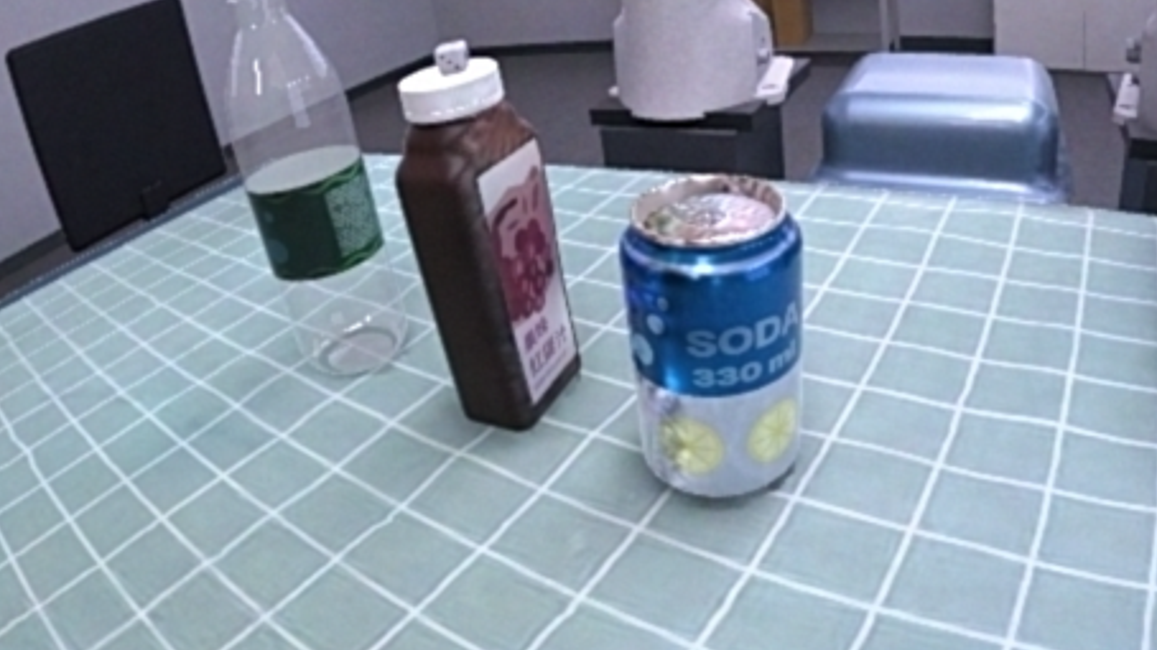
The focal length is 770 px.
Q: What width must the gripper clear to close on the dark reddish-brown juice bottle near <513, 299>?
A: 0.063 meters
